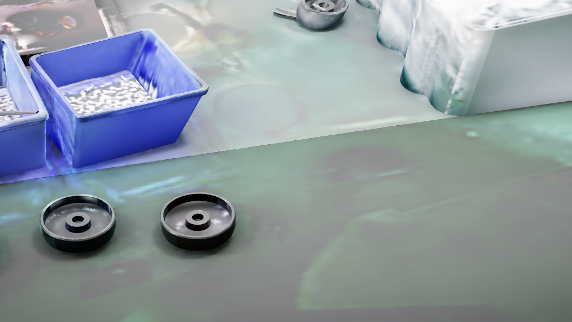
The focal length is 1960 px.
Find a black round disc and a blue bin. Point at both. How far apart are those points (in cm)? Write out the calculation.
Black round disc: at (67, 226), depth ≈ 163.9 cm
Blue bin: at (68, 133), depth ≈ 171.5 cm
Difference across the image ≈ 7.9 cm
Depth difference = 171.5 - 163.9 = 7.6 cm
Total distance = √(difference across the image² + depth difference²) = √(7.9² + 7.6²) = 11.0 cm
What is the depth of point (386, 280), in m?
1.604
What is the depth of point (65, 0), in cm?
191.2
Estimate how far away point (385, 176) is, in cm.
171.9
